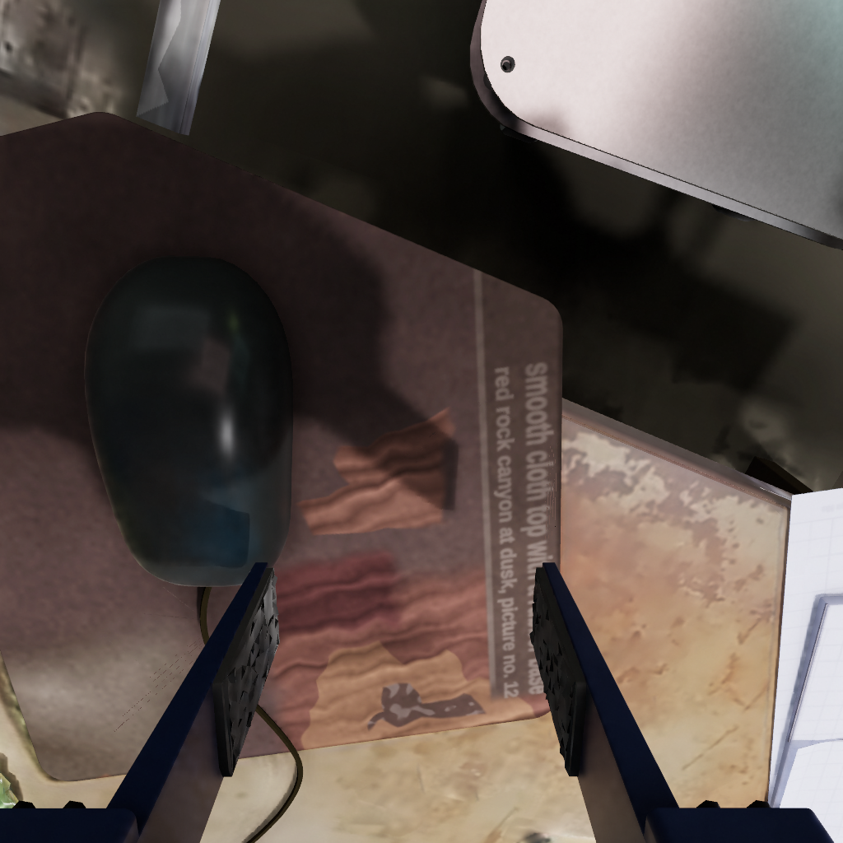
Looking at this frame, how far are the fingertips from the black computer mouse located at <224, 370>? Answer in cm. Tell me briefly. Answer: My estimate: 8.6 cm.
What left/right and up/down correction puts the spot at <67, 298> dead ahead of the jaws? Answer in cm. Tell me briefly. Answer: I'd say 10.6 cm left and 8.5 cm up.
How far left or right of the fingertips is the spot at <453, 461>? Answer in cm. Tell me briefly. Answer: Probably 1.6 cm right.
sideways and vertical correction to aim the gripper at the spot at <58, 526>? Answer in cm. Tell me briefly. Answer: Needs 12.5 cm left and 0.4 cm up to point at the spot at <58, 526>.
The spot at <67, 298> — how far ahead of the fingertips along the approach axis? Answer in cm. Tell me briefly. Answer: Estimated 3.7 cm.
